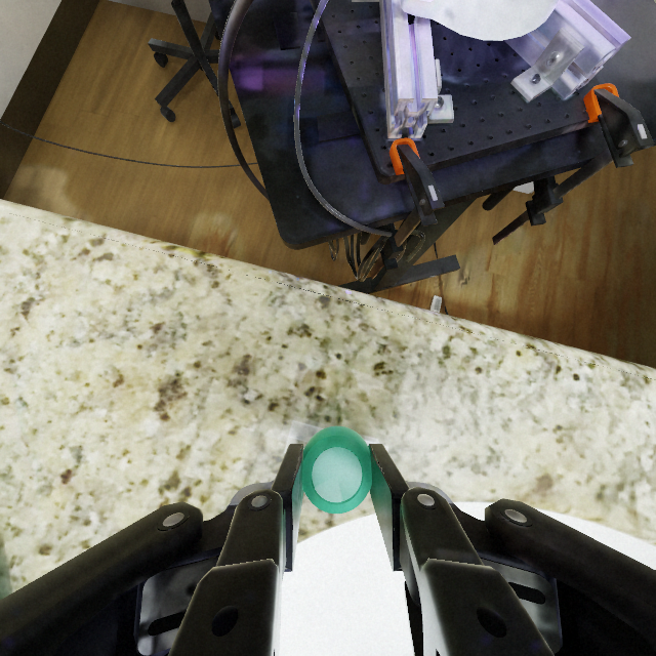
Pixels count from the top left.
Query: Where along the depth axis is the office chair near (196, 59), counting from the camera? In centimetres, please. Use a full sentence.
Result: Along the camera's viewing axis, the office chair near (196, 59) is 100 centimetres out.
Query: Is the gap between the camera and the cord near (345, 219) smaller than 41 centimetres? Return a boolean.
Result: true
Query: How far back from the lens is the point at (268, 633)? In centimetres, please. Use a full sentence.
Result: Seen from the camera, the point at (268, 633) lies at a depth of 3 centimetres.
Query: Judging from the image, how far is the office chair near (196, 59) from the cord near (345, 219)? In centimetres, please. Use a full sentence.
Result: Measured point to point, the office chair near (196, 59) and the cord near (345, 219) are 147 centimetres apart.
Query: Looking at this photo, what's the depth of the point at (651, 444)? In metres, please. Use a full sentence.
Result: In camera coordinates, the point at (651, 444) has a depth of 0.12 metres.
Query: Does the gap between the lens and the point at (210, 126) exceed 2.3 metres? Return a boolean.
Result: false
